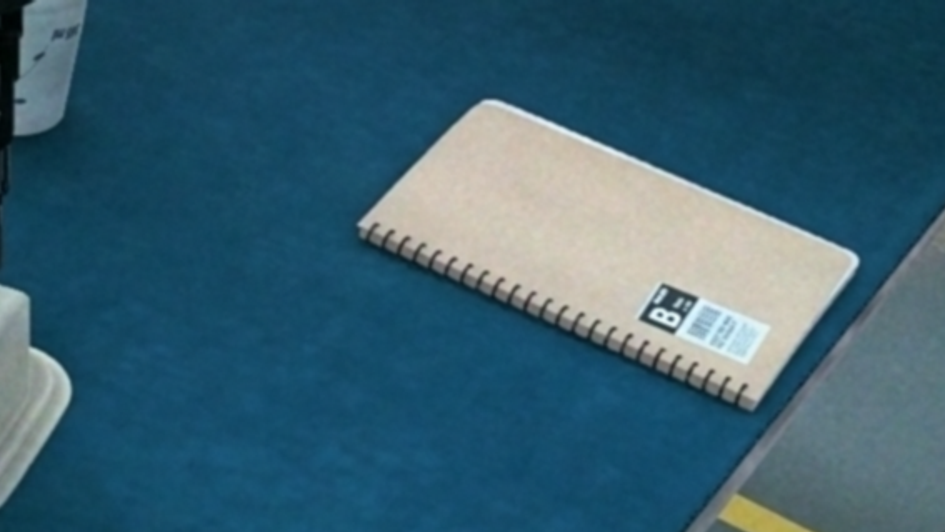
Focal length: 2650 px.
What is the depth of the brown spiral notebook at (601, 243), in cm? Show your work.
True size ≈ 21.1 cm
Edge pixels: (416, 163), (806, 333)
Size in pixels = √((806 − 416)² + (333 − 163)²) = 425 px
Distance from the camera = focal length × true size / size in pixels = 2650 × 21.1 / 425 = 131.6 cm
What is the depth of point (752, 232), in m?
1.32
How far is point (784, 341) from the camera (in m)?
1.26
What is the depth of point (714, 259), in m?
1.30
